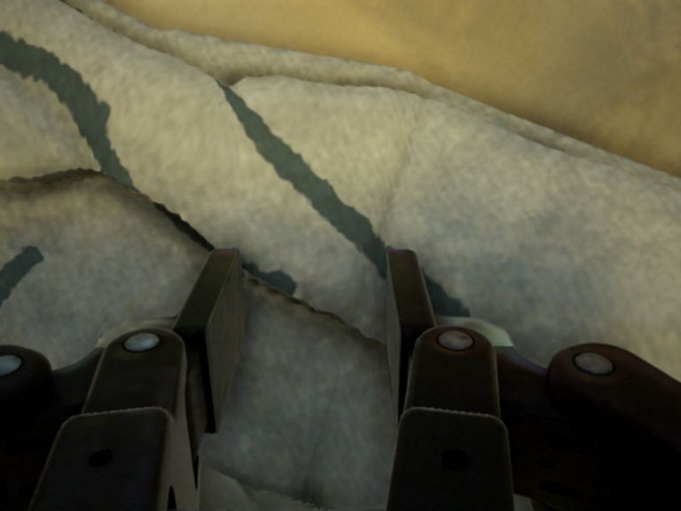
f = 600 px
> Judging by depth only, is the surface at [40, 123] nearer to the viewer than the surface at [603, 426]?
Nope
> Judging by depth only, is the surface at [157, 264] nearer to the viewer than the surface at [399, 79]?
Yep
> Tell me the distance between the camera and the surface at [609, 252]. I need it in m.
0.137 m
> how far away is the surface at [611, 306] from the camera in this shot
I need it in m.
0.132 m
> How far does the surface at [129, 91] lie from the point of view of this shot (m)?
0.149 m
